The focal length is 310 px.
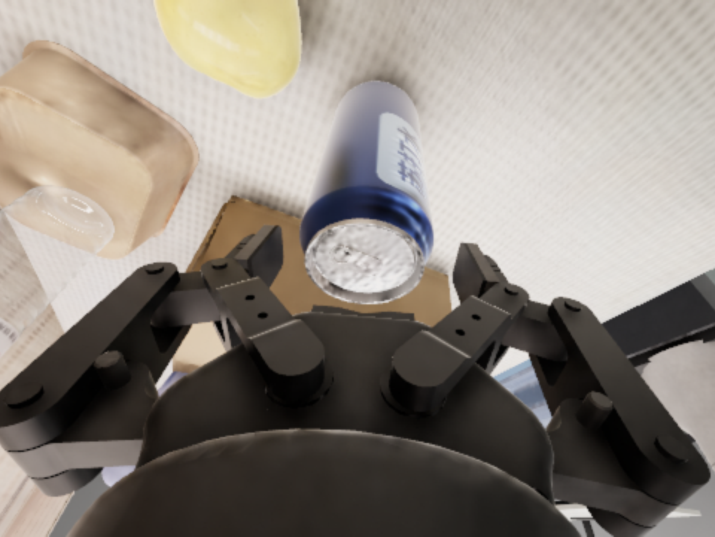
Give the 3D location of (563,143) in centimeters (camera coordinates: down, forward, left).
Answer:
(-10.1, 24.1, -17.0)

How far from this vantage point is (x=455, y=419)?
6.2 cm

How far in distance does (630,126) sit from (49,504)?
141.8 centimetres

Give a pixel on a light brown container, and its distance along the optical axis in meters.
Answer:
[75,142], 0.227 meters

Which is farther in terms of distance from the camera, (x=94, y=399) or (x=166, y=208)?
(x=166, y=208)

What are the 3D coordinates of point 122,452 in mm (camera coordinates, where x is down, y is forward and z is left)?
(37, 65, 47)

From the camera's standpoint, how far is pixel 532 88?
0.215 m

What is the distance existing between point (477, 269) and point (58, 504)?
1417mm

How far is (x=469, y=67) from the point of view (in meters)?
0.210

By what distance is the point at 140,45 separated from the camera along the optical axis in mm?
222

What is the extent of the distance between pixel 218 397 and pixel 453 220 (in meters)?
0.284

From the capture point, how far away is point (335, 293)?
0.515 ft

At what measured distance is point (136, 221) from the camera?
28.0 centimetres

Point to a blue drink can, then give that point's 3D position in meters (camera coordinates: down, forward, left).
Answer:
(383,188), at (-0.033, 0.127, -0.012)

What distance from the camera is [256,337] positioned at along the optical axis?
6.9 cm

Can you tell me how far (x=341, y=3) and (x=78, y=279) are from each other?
18.68 inches

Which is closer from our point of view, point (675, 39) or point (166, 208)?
point (675, 39)

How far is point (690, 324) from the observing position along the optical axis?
0.421 metres

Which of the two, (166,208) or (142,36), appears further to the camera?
(166,208)
